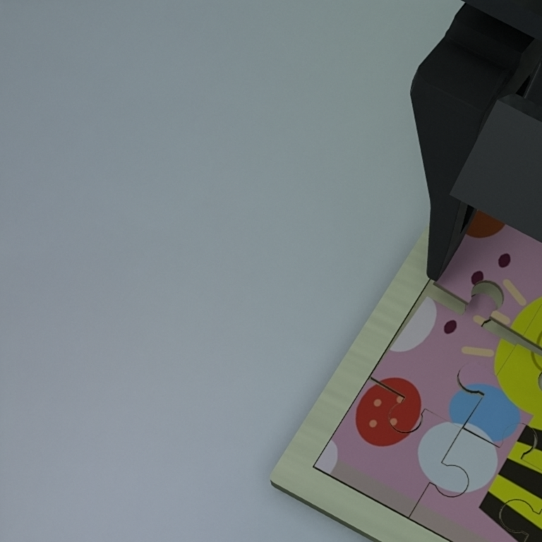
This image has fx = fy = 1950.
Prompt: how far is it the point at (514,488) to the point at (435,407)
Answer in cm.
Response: Around 3.1 centimetres.

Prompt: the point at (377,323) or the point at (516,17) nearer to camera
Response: Should be the point at (516,17).

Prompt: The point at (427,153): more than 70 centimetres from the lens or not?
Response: no

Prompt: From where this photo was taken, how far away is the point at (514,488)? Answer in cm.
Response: Depth: 52.1 centimetres.

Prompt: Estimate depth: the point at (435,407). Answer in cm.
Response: 53.4 centimetres.

